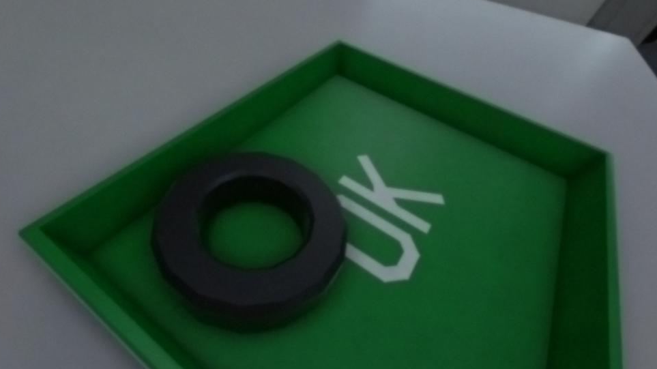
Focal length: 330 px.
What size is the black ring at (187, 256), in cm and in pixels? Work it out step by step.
Physical size ≈ 4.0 cm
Edges: (161, 275), (341, 207)
Size in pixels = sqrt((341 - 161)^2 + (275 - 207)^2) = 192 px
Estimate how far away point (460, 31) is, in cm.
20.5
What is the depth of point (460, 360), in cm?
6.7
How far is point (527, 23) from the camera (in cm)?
23.2
